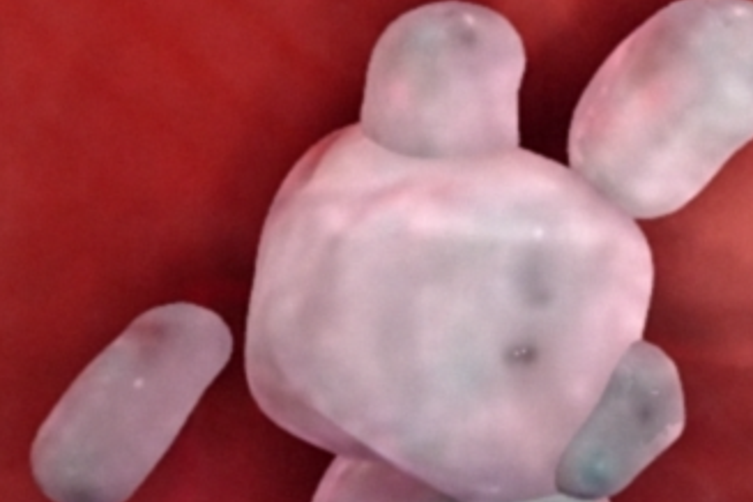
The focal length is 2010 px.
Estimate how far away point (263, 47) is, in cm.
20.8
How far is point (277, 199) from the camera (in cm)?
19.4
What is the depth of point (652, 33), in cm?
18.8
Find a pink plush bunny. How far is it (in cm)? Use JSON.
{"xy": [445, 236], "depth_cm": 18.1}
